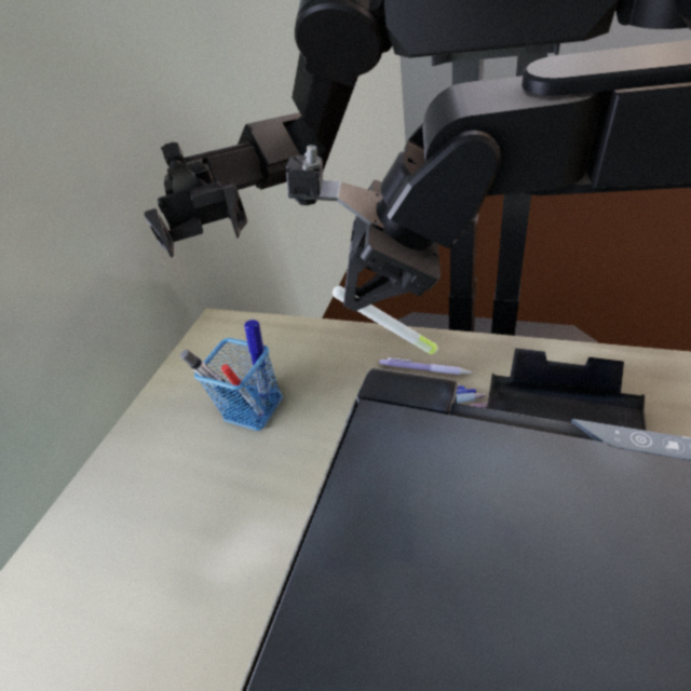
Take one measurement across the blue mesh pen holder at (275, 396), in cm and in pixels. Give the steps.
Real size ≈ 8.9 cm
Opposite edges: (215, 406), (276, 381)
Apparent size = sqrt((276 - 215)^2 + (406 - 381)^2) = 66 px
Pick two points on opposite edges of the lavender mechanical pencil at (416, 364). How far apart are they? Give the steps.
Real size ≈ 13.1 cm
Opposite edges: (380, 360), (471, 372)
Apparent size = sqrt((471 - 380)^2 + (372 - 360)^2) = 92 px
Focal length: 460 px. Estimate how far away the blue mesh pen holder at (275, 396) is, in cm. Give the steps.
Distance = focal length * real size / apparent size = 460 * 8.9 / 66 = 62.0 cm
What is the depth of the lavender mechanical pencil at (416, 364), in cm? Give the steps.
Distance = focal length * real size / apparent size = 460 * 13.1 / 92 = 65.5 cm
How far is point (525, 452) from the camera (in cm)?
35.9
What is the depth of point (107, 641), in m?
0.471
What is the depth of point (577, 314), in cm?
173.9
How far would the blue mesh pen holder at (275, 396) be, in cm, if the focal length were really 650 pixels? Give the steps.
Distance = focal length * real size / apparent size = 650 * 8.9 / 66 = 87.7 cm
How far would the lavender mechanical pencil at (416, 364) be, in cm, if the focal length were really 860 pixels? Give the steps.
Distance = focal length * real size / apparent size = 860 * 13.1 / 92 = 122.5 cm
